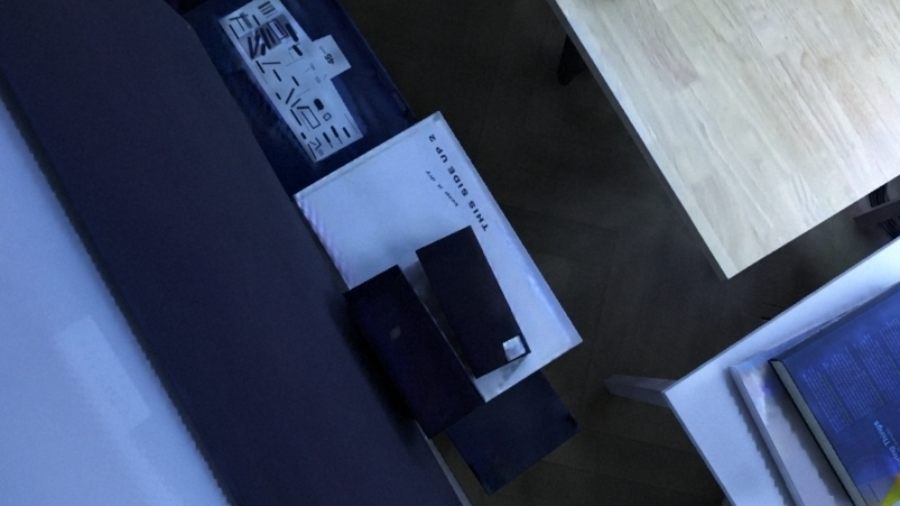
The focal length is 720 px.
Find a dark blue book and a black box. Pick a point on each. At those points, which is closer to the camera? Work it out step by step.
Dark blue book: at (860, 375), depth ≈ 86.5 cm
Black box: at (470, 276), depth ≈ 102.2 cm
Compare the depths: 86.5 < 102.2
Closer: dark blue book
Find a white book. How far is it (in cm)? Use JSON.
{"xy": [780, 423], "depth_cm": 90.0}
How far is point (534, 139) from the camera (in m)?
1.687
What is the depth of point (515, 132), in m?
1.686
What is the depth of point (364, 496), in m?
0.686
